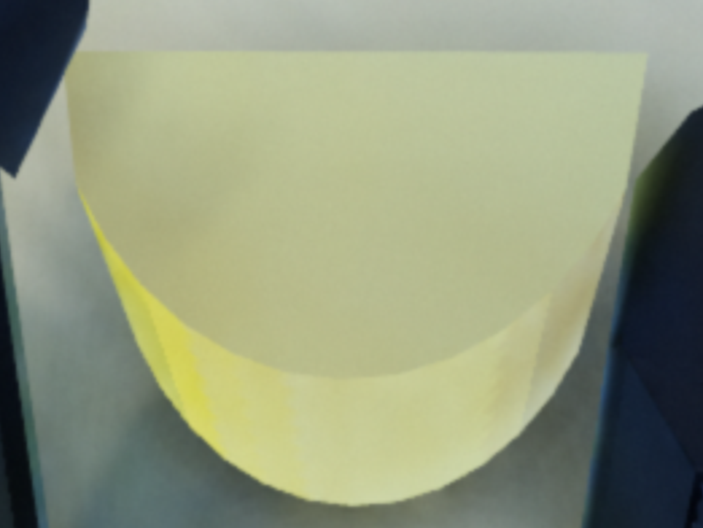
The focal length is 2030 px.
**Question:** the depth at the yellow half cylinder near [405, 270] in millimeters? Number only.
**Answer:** 114

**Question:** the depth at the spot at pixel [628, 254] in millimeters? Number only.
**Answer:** 119

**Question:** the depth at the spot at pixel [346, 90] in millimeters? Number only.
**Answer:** 118

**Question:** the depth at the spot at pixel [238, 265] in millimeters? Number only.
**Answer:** 114

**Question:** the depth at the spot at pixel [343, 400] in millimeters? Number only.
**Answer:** 116

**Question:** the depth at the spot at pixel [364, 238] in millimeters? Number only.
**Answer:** 114

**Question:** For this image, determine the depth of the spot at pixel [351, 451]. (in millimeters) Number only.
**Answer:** 127

